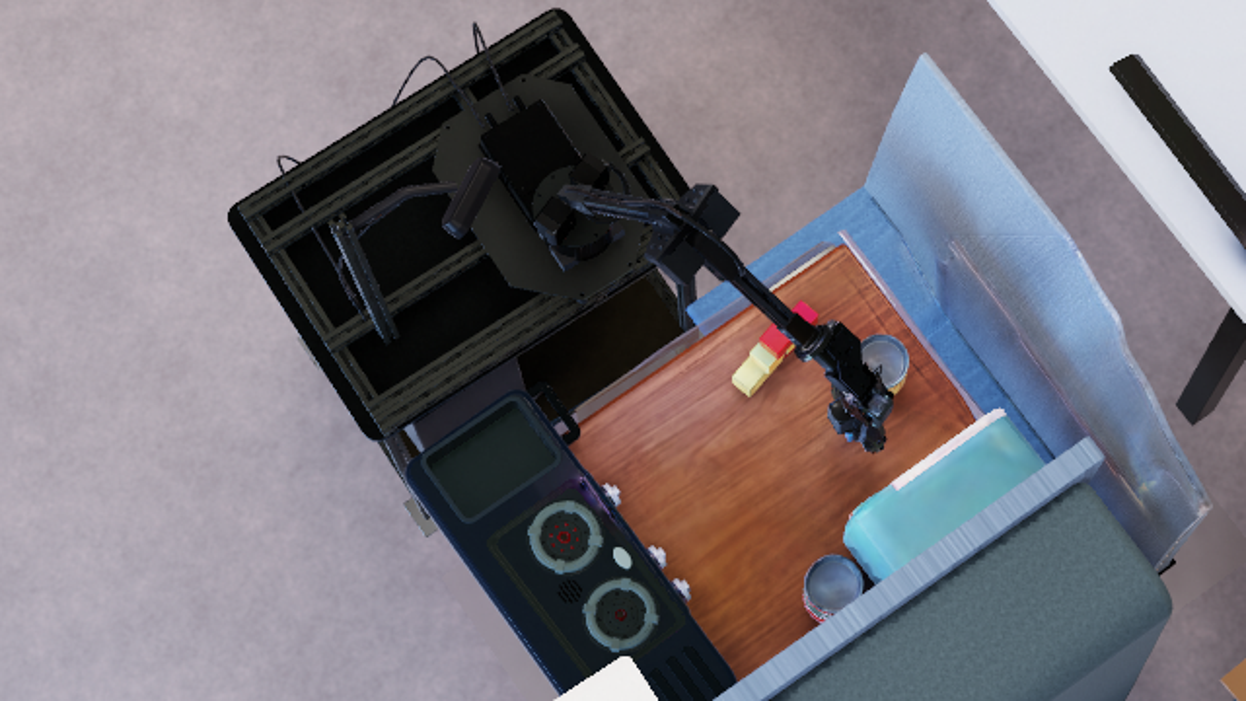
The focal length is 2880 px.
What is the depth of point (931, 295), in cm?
372.9
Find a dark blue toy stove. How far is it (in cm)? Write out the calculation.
Pixel: (505, 458)
Opposite edges: (504, 619), (632, 530)
Span in the image = sqrt((632 - 504)**2 + (619 - 530)**2) = 156 px
Physical span ~ 18.2 cm
Depth = focal length * physical span / span in the image = 2880 * 18.2 / 156 = 336.0 cm
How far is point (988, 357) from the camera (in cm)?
367.9
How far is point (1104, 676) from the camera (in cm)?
319.2
